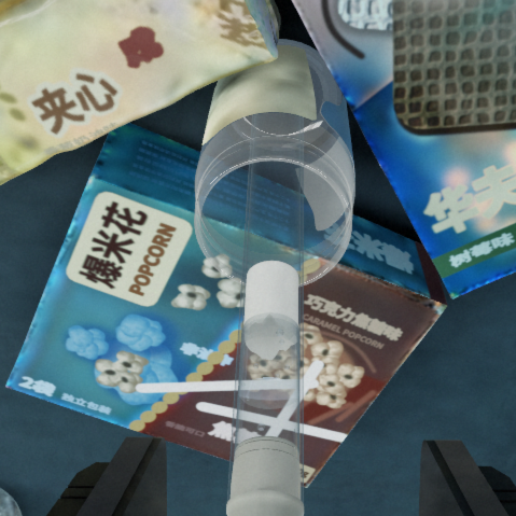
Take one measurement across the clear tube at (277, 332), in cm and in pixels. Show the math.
Real size: about 2.0 cm
Endpoints: (238, 332), (303, 332)
Apparent size = 303 - 238 = 65 px
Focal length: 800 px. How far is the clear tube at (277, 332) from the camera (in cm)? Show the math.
Depth = focal length * real size / apparent size = 800 * 2.0 / 65 = 24.6 cm
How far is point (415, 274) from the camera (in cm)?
36.8
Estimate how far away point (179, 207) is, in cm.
33.0
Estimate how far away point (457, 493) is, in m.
0.124
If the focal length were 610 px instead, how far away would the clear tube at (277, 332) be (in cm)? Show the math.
Depth = focal length * real size / apparent size = 610 * 2.0 / 65 = 18.8 cm
